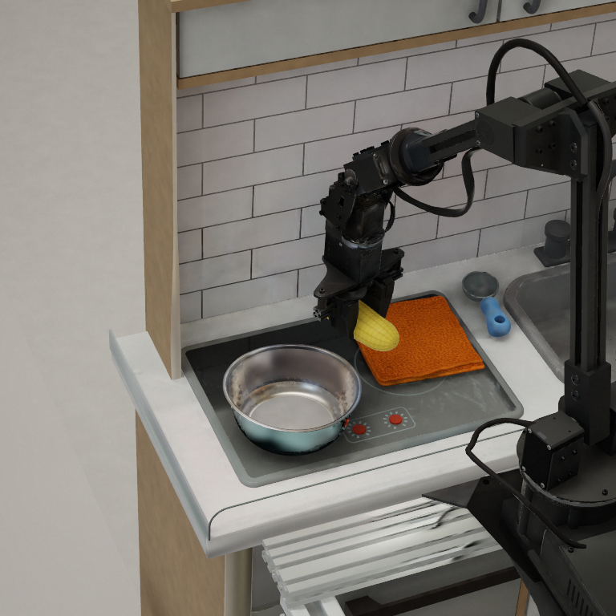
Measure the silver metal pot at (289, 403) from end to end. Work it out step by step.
True size ≈ 11.6 cm
Opposite edges: (227, 400), (359, 400)
Size in pixels = 359 - 227 = 132 px
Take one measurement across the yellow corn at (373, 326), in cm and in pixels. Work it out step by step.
True size ≈ 3.0 cm
Opposite edges: (362, 343), (382, 316)
Size in pixels = √((382 - 362)² + (343 - 316)²) = 34 px
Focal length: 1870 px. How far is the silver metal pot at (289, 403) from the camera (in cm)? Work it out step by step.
Depth = focal length · true size / size in pixels = 1870 · 11.6 / 132 = 164.3 cm
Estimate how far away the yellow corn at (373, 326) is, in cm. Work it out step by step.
Depth = focal length · true size / size in pixels = 1870 · 3.0 / 34 = 165.0 cm
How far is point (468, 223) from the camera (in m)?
1.864
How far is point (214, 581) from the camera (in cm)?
168.0
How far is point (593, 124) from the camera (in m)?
1.313
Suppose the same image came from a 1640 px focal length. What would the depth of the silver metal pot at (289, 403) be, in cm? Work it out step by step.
Depth = focal length · true size / size in pixels = 1640 · 11.6 / 132 = 144.1 cm
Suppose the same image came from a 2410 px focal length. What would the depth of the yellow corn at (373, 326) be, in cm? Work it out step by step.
Depth = focal length · true size / size in pixels = 2410 · 3.0 / 34 = 212.6 cm
